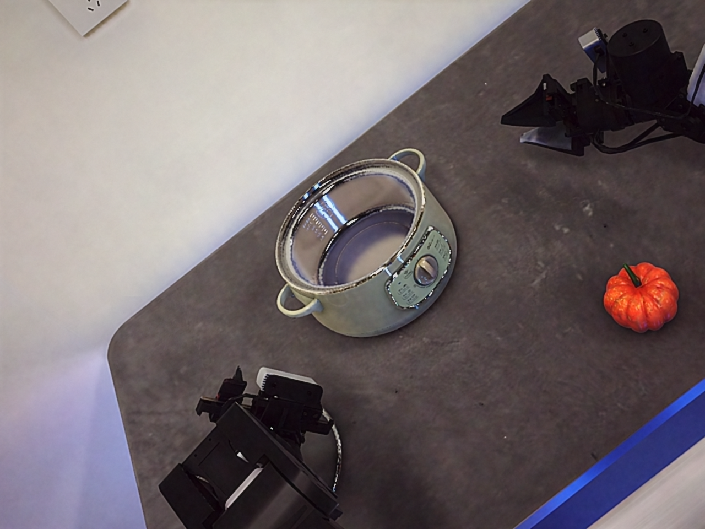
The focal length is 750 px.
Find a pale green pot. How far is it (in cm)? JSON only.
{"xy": [348, 253], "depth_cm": 115.1}
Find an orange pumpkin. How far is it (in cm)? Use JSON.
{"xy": [656, 295], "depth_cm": 85.9}
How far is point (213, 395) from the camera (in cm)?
118.5
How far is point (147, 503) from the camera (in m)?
1.120
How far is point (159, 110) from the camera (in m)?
1.217
